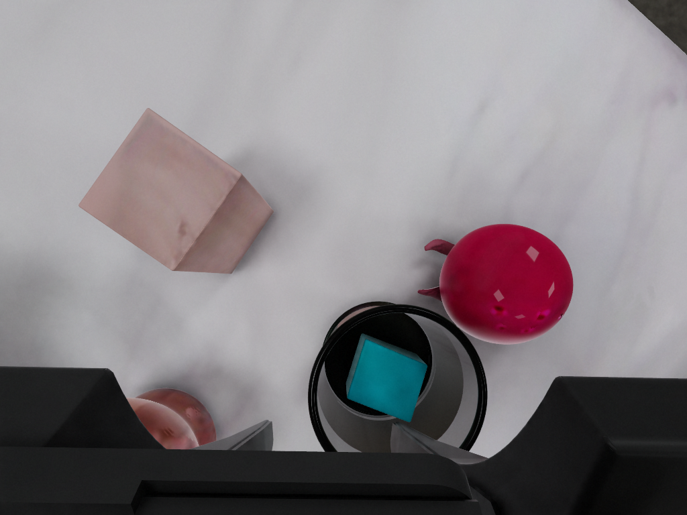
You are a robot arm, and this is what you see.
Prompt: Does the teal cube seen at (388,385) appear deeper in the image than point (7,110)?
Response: nope

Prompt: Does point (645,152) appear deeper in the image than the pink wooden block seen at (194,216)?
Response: yep

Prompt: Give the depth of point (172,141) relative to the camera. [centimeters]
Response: approximately 20.1 centimeters

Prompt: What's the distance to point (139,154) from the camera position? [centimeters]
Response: approximately 20.1 centimeters

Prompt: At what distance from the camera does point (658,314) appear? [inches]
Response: approximately 12.0 inches

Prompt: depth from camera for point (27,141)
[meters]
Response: approximately 0.302 meters

